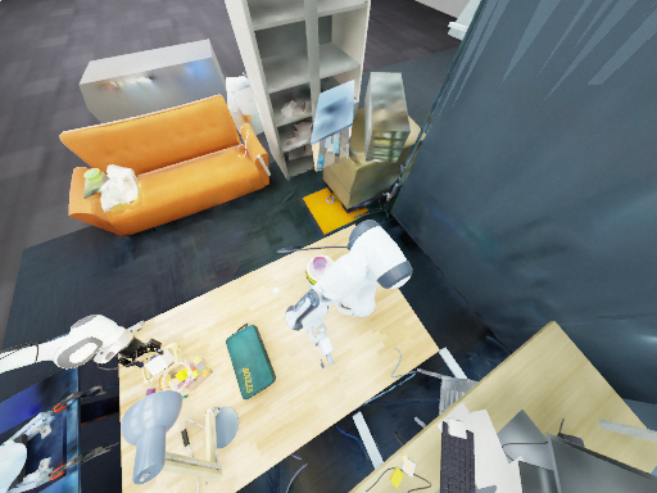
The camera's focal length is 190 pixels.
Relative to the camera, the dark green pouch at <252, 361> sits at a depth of 96.7 cm.
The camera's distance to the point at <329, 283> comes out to 58.3 cm.
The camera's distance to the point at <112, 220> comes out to 182.5 cm.
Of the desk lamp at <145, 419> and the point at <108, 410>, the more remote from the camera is the point at <108, 410>.
